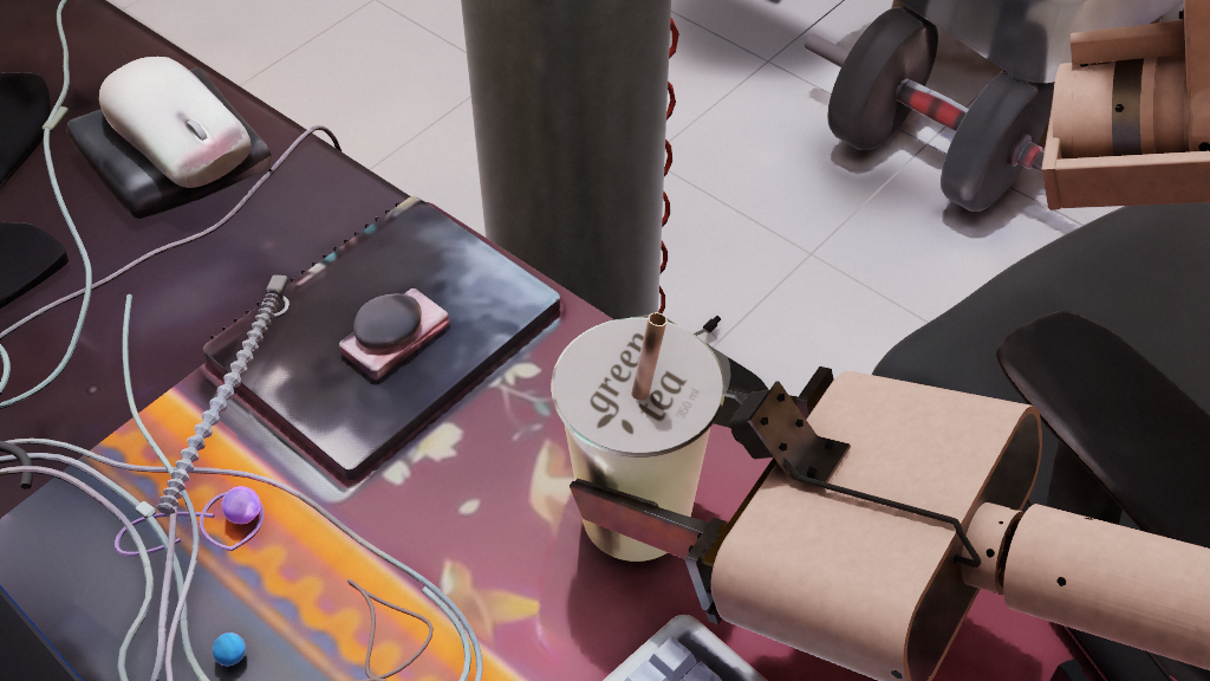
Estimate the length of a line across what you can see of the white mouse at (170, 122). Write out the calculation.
Physical size: about 6.1 cm
Opposite edges: (141, 152), (206, 87)
Size in pixels = sqrt((206 - 141)^2 + (152 - 87)^2) = 92 px
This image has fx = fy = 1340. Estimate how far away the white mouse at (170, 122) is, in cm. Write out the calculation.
Depth = focal length * physical size / size in pixels = 1340 * 6.1 / 92 = 88.8 cm
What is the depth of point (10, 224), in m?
0.879
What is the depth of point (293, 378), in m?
0.798
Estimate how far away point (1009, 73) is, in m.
1.806
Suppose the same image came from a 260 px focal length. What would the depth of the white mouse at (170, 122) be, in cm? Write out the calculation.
Depth = focal length * physical size / size in pixels = 260 * 6.1 / 92 = 17.2 cm
